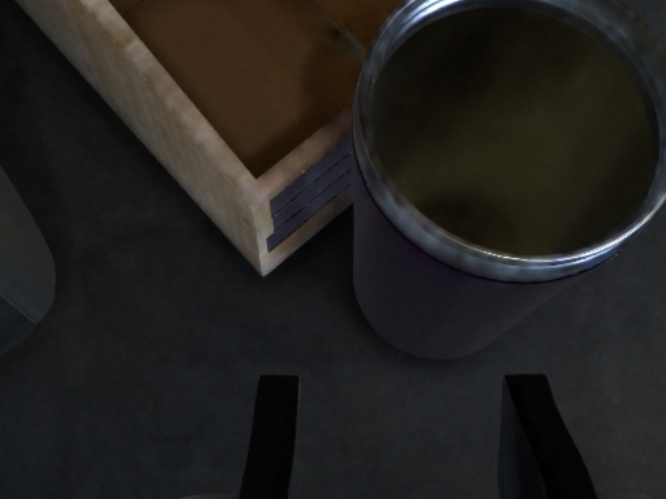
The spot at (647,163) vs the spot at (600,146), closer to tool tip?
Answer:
the spot at (647,163)
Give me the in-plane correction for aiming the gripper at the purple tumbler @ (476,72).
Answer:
right 32mm, then up 23mm
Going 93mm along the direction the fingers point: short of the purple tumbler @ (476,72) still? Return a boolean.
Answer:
true
